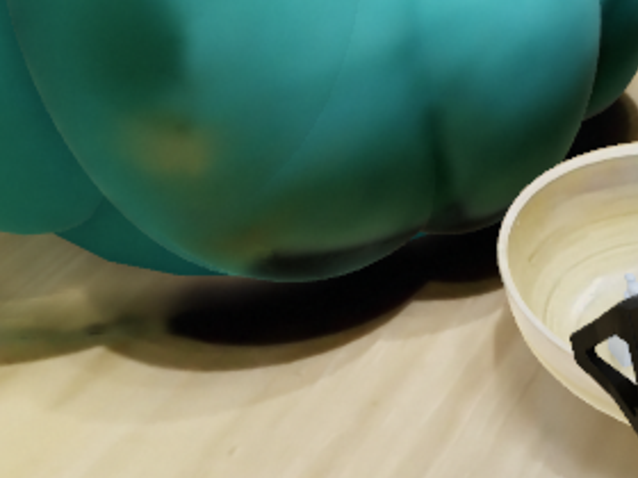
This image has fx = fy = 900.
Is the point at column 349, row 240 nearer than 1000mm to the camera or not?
Yes.

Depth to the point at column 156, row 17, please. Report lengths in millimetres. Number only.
540

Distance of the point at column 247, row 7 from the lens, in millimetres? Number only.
540

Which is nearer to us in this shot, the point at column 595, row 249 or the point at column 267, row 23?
point at column 267, row 23

